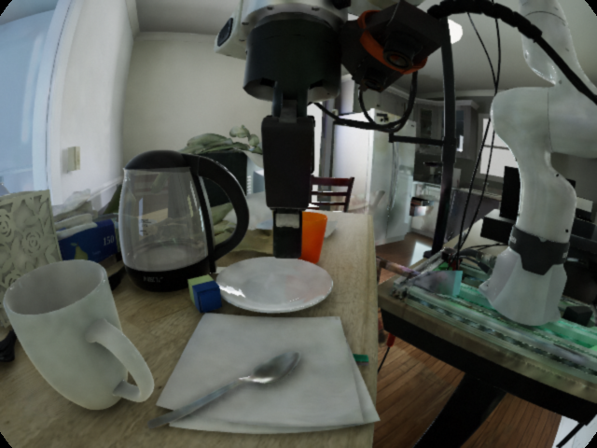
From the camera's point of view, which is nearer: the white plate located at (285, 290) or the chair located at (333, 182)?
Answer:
The white plate
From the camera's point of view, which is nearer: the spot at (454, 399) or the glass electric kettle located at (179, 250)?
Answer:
The glass electric kettle located at (179, 250)
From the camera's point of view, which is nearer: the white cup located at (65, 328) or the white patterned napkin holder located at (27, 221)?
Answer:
The white cup
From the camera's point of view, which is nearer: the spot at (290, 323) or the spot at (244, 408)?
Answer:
The spot at (244, 408)
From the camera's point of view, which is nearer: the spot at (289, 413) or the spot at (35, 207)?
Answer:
The spot at (289, 413)
